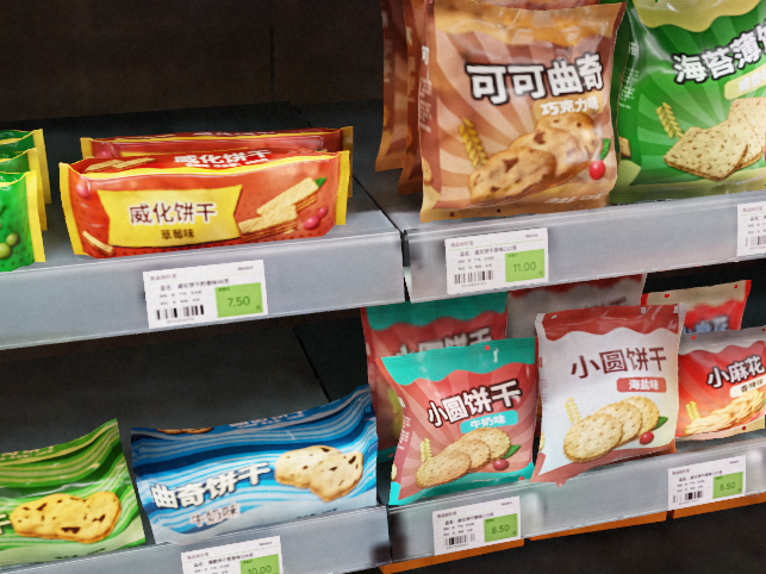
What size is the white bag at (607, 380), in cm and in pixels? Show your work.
Real size ≈ 13.9 cm
Edge pixels: (605, 465), (610, 306)
Size in the image = sqrt((610 - 605)^2 + (465 - 306)^2) = 159 px
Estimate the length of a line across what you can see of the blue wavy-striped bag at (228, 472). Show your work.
Real size ≈ 19.6 cm
Edge pixels: (138, 490), (377, 445)
Size in the image = sqrt((377 - 138)^2 + (490 - 445)^2) = 243 px
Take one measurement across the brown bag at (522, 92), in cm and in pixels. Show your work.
Real size ≈ 14.3 cm
Edge pixels: (521, 214), (523, 9)
Size in the image = sqrt((523 - 521)^2 + (214 - 9)^2) = 205 px
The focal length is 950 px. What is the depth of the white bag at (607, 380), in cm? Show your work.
Distance from the camera = focal length * real size / size in the image = 950 * 13.9 / 159 = 83.1 cm
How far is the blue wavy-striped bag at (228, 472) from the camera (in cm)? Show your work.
Distance from the camera = focal length * real size / size in the image = 950 * 19.6 / 243 = 76.6 cm
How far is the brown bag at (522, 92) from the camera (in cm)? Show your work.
Distance from the camera = focal length * real size / size in the image = 950 * 14.3 / 205 = 66.3 cm
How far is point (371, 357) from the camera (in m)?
0.814
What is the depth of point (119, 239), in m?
0.622
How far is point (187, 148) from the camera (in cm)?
66.8
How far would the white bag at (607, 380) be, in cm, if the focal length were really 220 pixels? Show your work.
Distance from the camera = focal length * real size / size in the image = 220 * 13.9 / 159 = 19.2 cm
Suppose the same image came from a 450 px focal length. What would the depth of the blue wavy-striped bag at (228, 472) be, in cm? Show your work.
Distance from the camera = focal length * real size / size in the image = 450 * 19.6 / 243 = 36.3 cm
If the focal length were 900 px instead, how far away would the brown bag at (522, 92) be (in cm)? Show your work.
Distance from the camera = focal length * real size / size in the image = 900 * 14.3 / 205 = 62.8 cm
